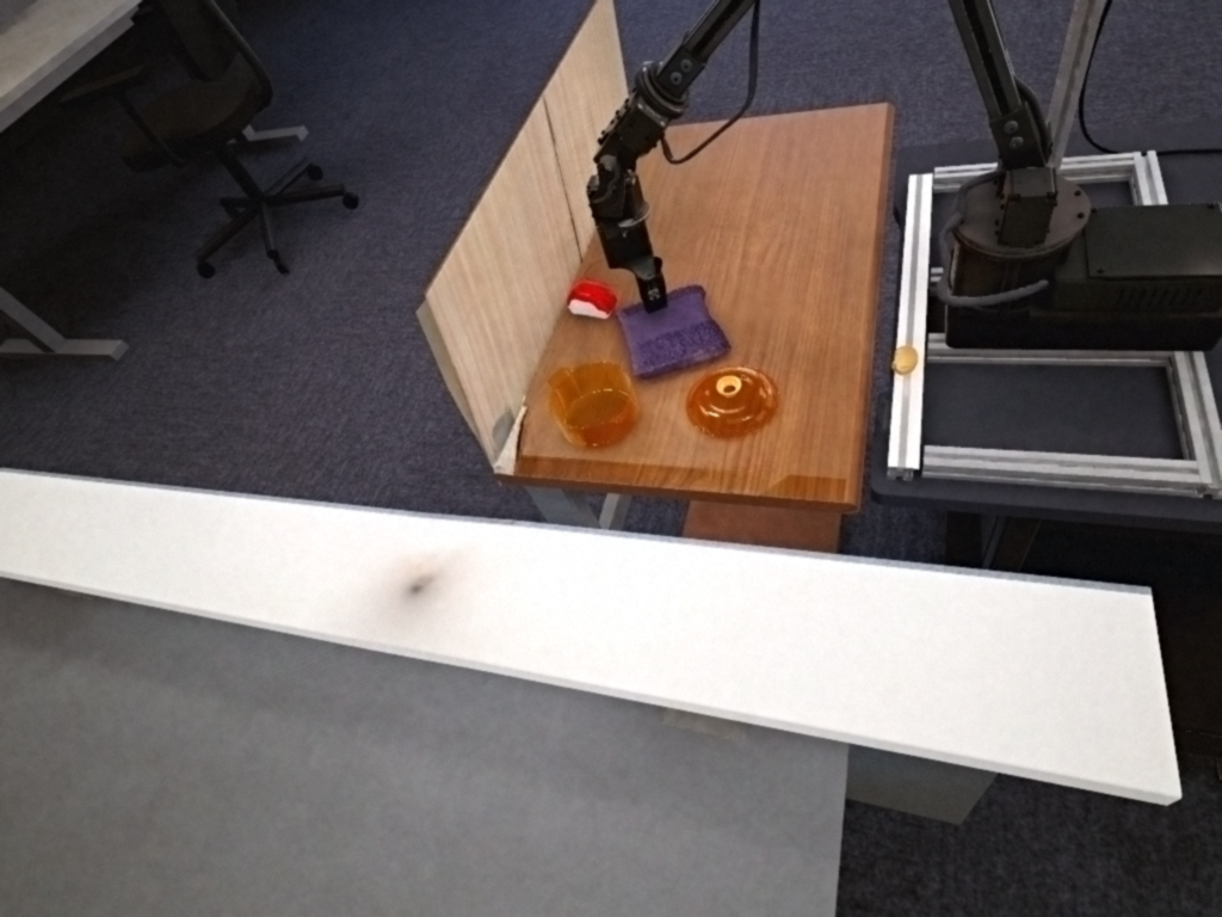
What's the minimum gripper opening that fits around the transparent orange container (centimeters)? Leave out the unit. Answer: 8.5
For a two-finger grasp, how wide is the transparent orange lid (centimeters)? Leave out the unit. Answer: 8.8
